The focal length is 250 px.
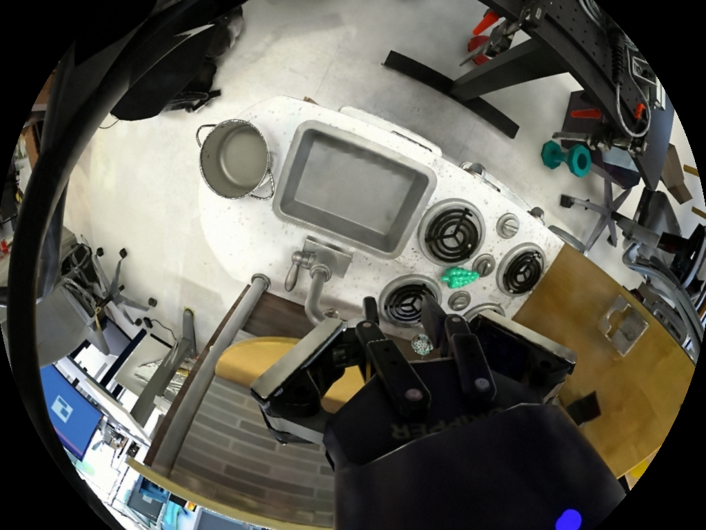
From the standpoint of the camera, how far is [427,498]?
1.05 inches

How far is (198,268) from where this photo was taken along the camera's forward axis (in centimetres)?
117.0

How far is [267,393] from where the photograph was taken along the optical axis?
71mm

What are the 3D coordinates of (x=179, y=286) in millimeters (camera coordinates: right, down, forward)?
(-1056, 132, 1240)

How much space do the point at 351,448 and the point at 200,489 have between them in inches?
10.50

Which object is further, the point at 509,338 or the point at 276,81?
the point at 276,81

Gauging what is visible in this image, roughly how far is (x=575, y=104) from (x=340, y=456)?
1.39 meters

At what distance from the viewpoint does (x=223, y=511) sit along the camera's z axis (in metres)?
0.08

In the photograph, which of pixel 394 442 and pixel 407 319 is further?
pixel 407 319

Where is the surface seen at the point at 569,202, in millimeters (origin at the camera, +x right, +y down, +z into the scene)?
(1029, -297, 829)

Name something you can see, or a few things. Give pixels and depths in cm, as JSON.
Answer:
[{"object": "desk chair", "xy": [81, 312], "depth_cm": 81.0}, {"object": "teal octagonal spool", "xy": [551, 154], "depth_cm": 76.4}, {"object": "tap lever", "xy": [300, 257], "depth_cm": 41.1}, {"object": "silver metal pot", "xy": [229, 151], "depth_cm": 37.2}]

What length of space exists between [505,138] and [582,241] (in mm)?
810

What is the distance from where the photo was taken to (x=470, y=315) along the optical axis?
51.6cm

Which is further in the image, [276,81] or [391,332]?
[276,81]

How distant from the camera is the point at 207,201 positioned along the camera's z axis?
1.376 ft

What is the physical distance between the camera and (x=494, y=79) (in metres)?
0.43

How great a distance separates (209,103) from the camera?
2.547 ft

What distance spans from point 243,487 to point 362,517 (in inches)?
10.81
